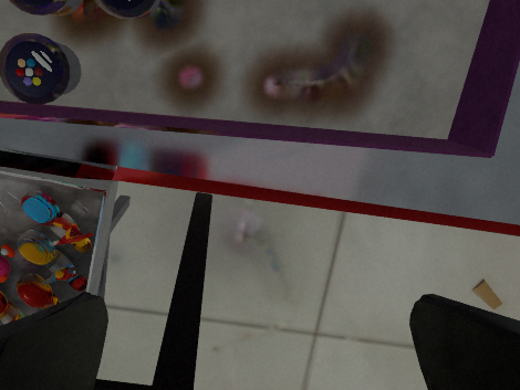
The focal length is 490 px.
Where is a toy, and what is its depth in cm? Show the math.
Location: (40, 203)
Endpoints: (23, 195), (85, 251)
Size in pixels = sqrt((85 - 23)^2 + (251 - 195)^2) = 84 px
True size ≈ 10.1 cm
Depth = focal length * true size / size in pixels = 490 * 10.1 / 84 = 58.9 cm
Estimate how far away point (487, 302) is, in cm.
137.5
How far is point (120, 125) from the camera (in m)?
0.34
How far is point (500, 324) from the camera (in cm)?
9.7
